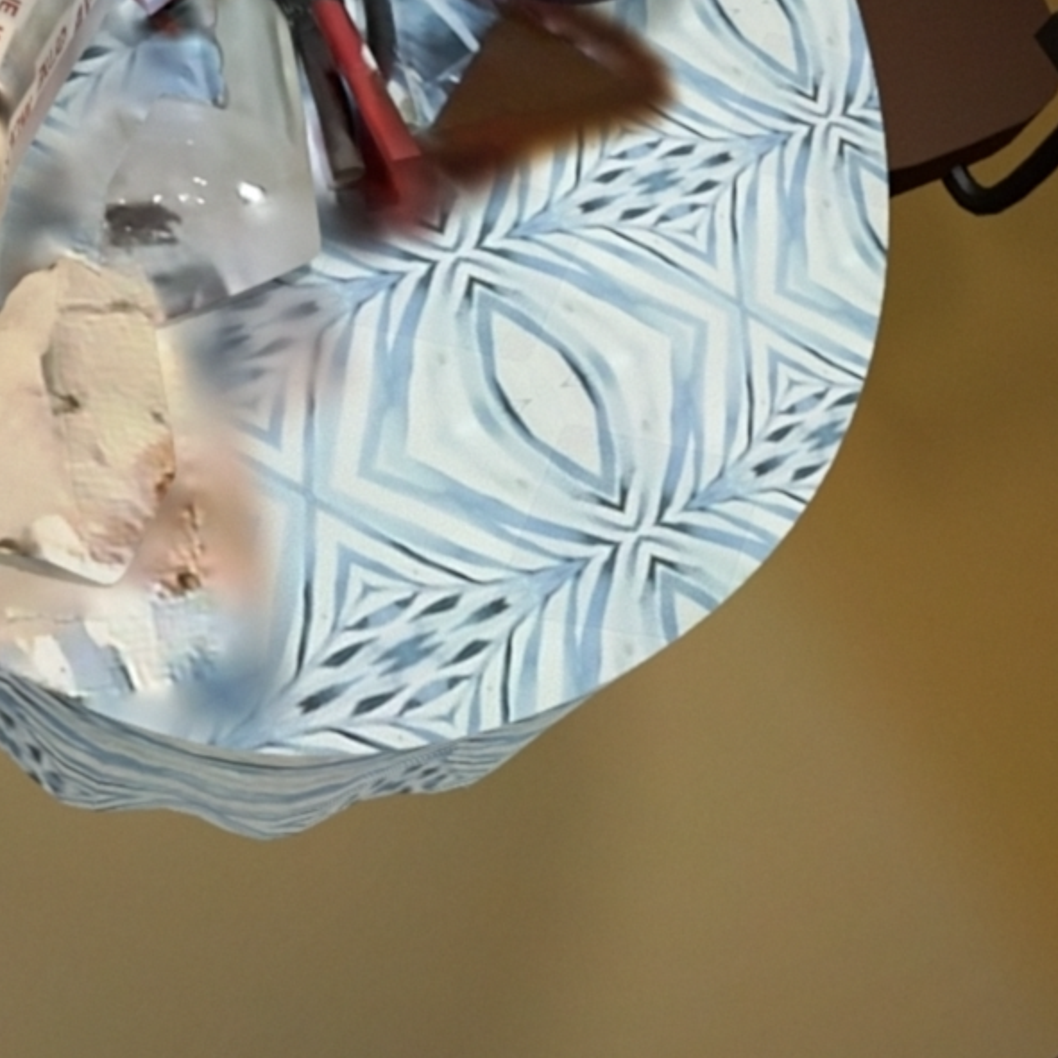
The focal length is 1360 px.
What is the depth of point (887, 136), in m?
1.257
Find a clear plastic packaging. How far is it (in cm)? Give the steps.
Position in the image: (170, 208)
Edge pixels: (119, 161), (307, 139)
Apparent size = sqrt((307 - 119)^2 + (161 - 139)^2) = 189 px
Actual size: about 8.9 cm
Depth = focal length * actual size / apparent size = 1360 * 8.9 / 189 = 64.0 cm
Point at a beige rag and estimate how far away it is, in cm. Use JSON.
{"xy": [72, 494], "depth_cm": 57.1}
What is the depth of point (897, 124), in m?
1.268
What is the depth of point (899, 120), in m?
1.270
